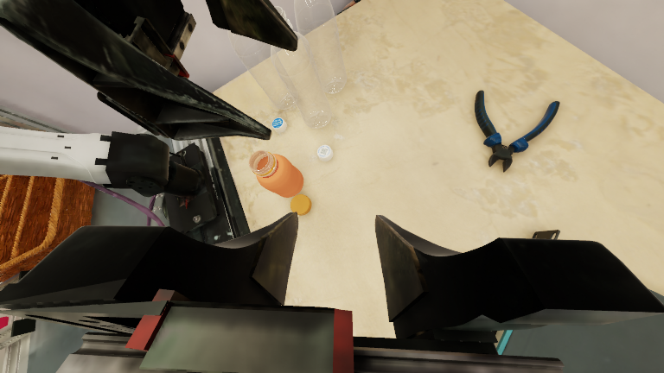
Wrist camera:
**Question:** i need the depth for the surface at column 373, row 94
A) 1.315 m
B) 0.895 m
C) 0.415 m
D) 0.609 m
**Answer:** C

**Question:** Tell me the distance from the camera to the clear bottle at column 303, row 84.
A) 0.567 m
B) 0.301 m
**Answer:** B

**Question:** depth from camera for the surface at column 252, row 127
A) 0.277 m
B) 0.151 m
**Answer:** B

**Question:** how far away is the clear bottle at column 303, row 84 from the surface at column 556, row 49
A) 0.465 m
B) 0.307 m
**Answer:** A

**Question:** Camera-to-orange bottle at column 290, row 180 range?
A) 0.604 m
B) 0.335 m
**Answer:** B

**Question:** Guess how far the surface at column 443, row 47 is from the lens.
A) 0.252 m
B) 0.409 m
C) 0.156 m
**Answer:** B

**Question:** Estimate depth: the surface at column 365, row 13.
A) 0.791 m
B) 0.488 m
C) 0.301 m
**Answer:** B

